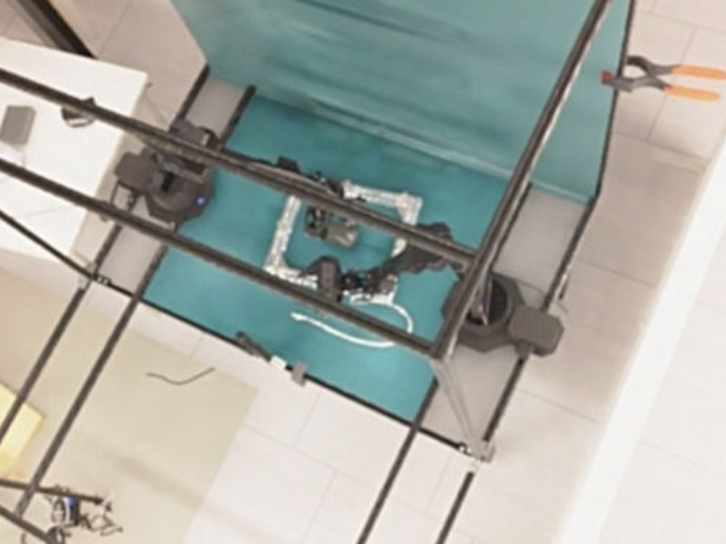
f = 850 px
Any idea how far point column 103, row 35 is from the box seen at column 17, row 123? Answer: 1.17 meters.
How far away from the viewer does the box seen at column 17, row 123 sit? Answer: 2.61 meters.
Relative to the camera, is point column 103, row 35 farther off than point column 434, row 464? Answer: Yes.
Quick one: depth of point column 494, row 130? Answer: 2.12 meters.
